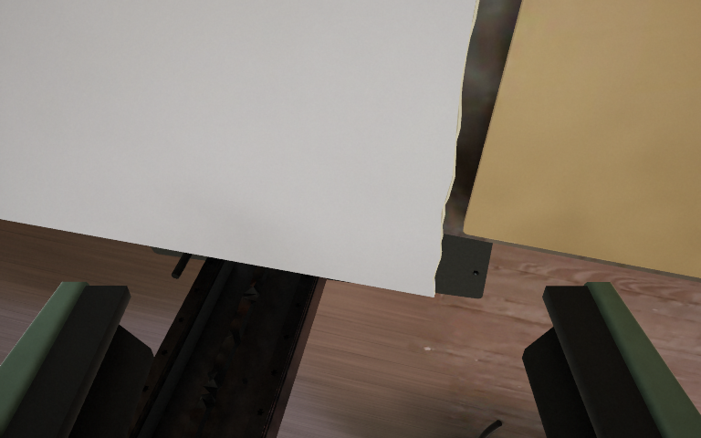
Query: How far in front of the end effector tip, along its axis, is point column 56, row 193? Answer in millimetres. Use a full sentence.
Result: Along the tool axis, point column 56, row 193 sits beyond the tool tip by 46 mm.
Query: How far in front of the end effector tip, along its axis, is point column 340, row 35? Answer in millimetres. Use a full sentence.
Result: Along the tool axis, point column 340, row 35 sits beyond the tool tip by 17 mm.
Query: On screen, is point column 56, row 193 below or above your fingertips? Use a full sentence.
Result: In the 2D image, point column 56, row 193 is above the fingertips.
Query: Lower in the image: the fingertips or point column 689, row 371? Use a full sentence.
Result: In the image, point column 689, row 371 appears lower than the fingertips.
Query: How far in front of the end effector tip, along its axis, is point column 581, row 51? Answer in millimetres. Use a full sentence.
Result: Along the tool axis, point column 581, row 51 sits beyond the tool tip by 8 mm.
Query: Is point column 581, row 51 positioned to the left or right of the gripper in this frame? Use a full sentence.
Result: Aligning the TCP with point column 581, row 51 requires a shift to the right.
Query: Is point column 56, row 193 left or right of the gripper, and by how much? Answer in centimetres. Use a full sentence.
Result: The lateral move that lines the hand up with point column 56, row 193 is 8.5 cm left.
